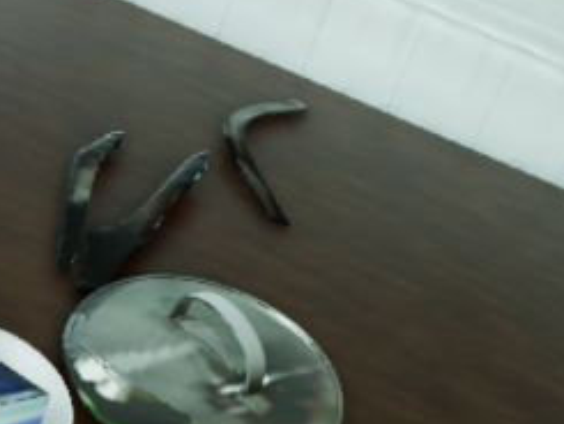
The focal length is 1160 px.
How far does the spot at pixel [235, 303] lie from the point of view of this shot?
approx. 82.8 cm

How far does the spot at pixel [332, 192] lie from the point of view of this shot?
approx. 104.5 cm

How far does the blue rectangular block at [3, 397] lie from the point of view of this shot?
approx. 60.8 cm

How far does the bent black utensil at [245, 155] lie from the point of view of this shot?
approx. 101.7 cm

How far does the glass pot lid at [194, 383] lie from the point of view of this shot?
approx. 73.1 cm

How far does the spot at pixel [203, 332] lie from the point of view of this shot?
approx. 77.3 cm

